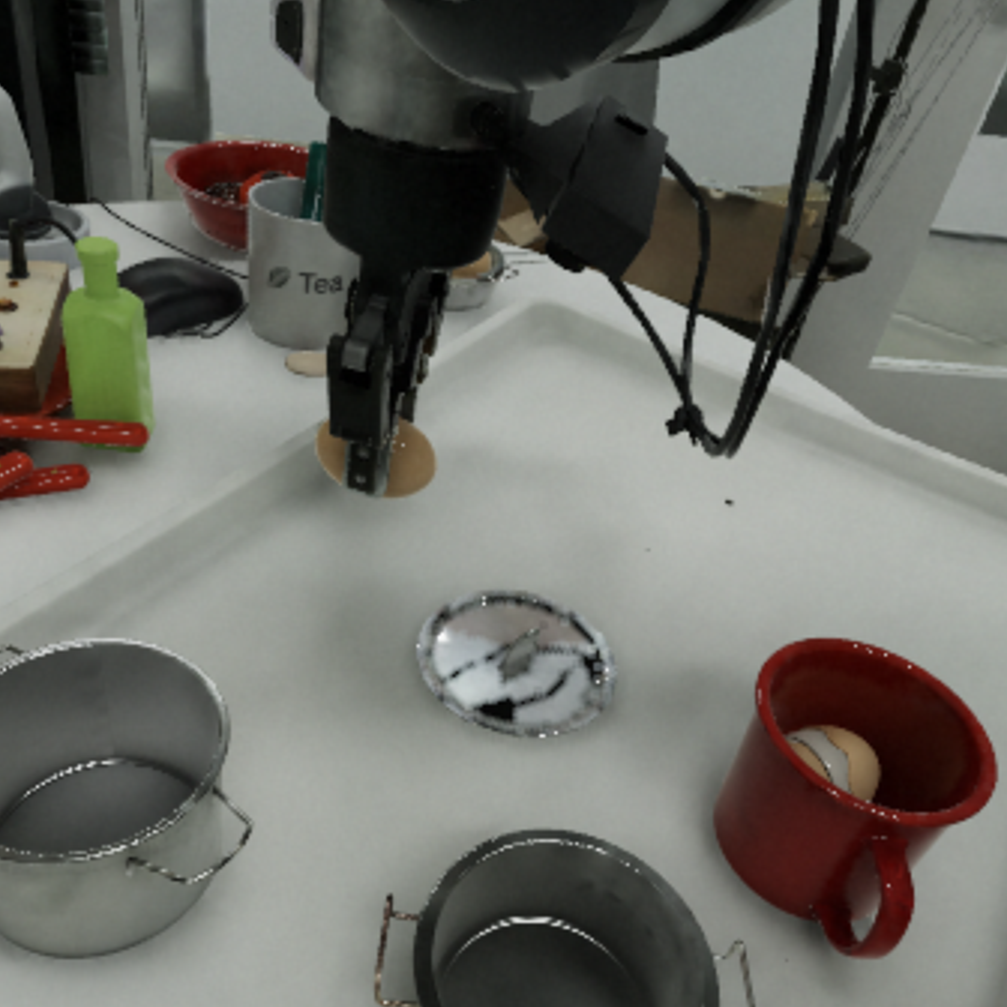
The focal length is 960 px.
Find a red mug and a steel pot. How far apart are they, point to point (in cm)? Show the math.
Red mug: pixel (927, 732), depth ≈ 39.5 cm
Steel pot: pixel (133, 807), depth ≈ 38.4 cm
Difference across the image ≈ 32.5 cm
Depth difference = 39.5 - 38.4 = 1.1 cm
Total distance = sqrt(difference across the image^2 + depth difference^2) = sqrt(32.5^2 + 1.1^2) = 32.5 cm
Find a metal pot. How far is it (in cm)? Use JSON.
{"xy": [537, 999], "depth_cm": 34.7}
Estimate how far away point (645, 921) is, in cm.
34.8
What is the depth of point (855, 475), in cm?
66.9
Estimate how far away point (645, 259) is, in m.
1.212
